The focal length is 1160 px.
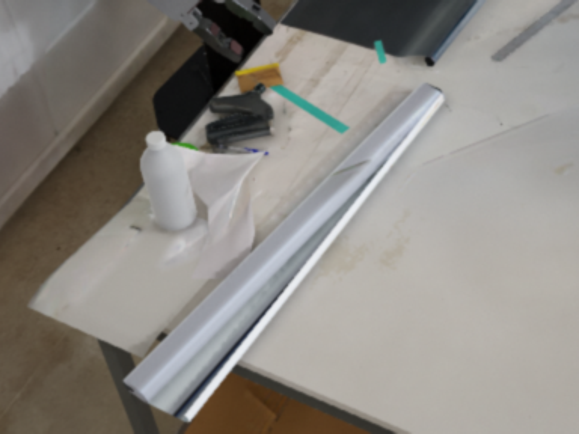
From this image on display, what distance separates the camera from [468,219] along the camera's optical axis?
2.283 meters

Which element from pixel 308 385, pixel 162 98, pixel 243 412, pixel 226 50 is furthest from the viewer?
pixel 162 98

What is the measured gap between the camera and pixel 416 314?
214.5 centimetres

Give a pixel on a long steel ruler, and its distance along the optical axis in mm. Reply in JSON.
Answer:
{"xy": [504, 53], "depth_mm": 2586}

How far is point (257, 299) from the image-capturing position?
2.206 metres

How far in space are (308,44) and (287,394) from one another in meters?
0.909

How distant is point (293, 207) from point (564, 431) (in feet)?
2.343

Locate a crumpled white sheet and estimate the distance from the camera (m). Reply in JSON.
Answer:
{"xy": [104, 302], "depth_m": 2.239}

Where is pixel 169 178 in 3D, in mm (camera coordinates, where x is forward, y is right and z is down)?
(2227, -231, -74)

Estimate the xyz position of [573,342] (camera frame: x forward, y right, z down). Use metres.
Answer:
(2.069, 0.506, 0.224)

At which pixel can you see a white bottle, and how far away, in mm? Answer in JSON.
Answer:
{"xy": [168, 166], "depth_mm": 2215}

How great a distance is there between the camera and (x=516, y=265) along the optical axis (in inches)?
86.40

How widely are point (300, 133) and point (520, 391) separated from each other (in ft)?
2.541

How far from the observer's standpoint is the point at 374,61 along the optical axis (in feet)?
8.588

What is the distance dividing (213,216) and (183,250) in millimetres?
95

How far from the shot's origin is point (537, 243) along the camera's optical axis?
2.225m

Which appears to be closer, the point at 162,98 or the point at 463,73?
the point at 463,73

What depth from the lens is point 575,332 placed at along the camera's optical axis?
6.834 ft

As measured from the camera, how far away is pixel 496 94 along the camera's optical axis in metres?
2.506

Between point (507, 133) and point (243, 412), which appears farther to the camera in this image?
point (243, 412)
